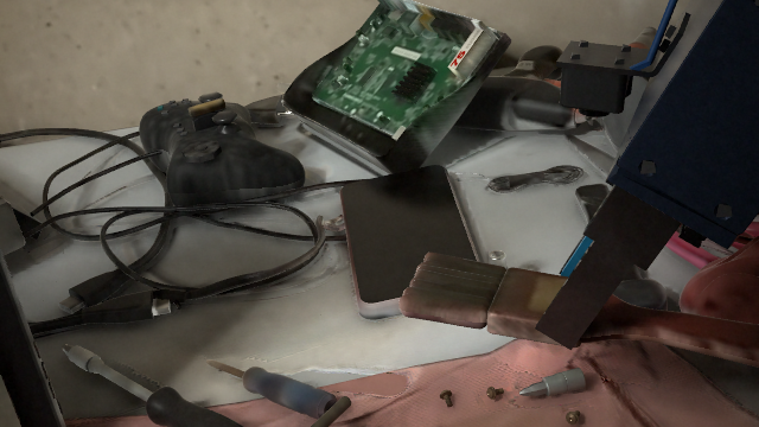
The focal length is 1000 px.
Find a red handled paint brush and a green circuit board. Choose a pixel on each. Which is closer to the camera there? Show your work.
Red handled paint brush: pixel (510, 303), depth: about 42.0 cm
Green circuit board: pixel (386, 80), depth: about 79.8 cm
Depths: 42.0 < 79.8
Closer: red handled paint brush
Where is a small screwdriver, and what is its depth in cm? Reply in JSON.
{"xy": [312, 397], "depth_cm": 50.2}
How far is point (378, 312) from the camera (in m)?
0.581
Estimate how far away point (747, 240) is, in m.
0.558
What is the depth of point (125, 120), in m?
0.951
